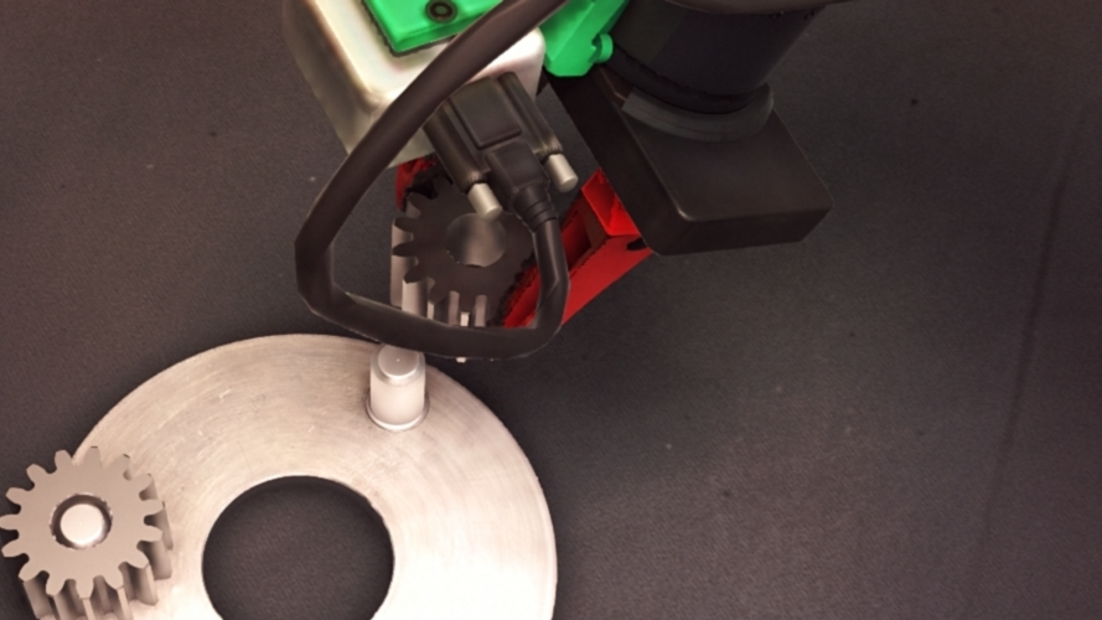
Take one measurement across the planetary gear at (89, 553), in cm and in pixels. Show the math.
Physical size ≈ 4.4 cm
Edges: (58, 450), (108, 613)
Apparent size = √((108 − 58)² + (613 − 450)²) = 170 px
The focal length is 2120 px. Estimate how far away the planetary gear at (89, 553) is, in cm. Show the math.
Depth = focal length × physical size ÷ apparent size = 2120 × 4.4 ÷ 170 = 54.9 cm
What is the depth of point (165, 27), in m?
0.652
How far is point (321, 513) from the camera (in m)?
0.576
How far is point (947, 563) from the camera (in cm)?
57.6
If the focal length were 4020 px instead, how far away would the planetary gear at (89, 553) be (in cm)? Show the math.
Depth = focal length × physical size ÷ apparent size = 4020 × 4.4 ÷ 170 = 104.0 cm
